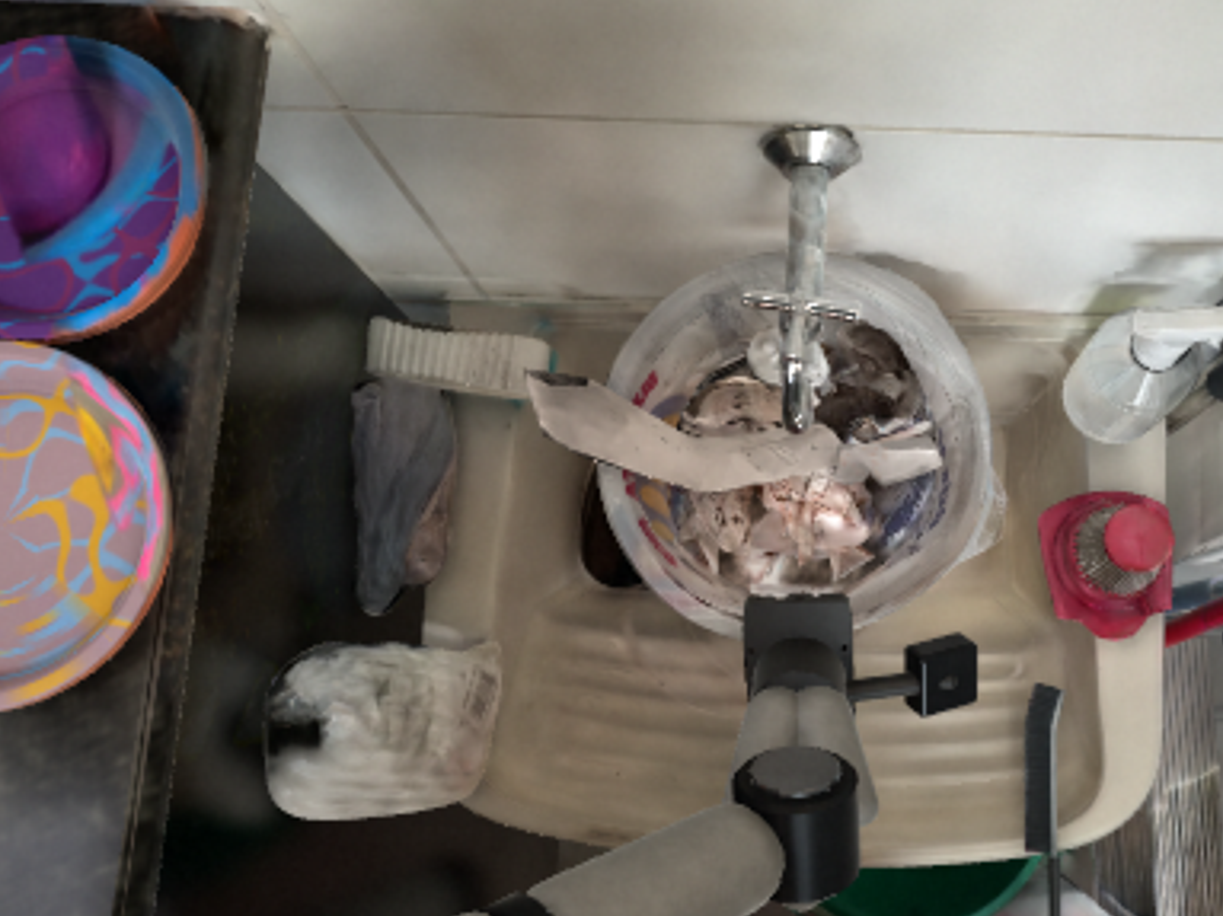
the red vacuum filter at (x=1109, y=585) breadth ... 9.3 cm
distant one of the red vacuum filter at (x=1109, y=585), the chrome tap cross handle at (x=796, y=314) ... The red vacuum filter
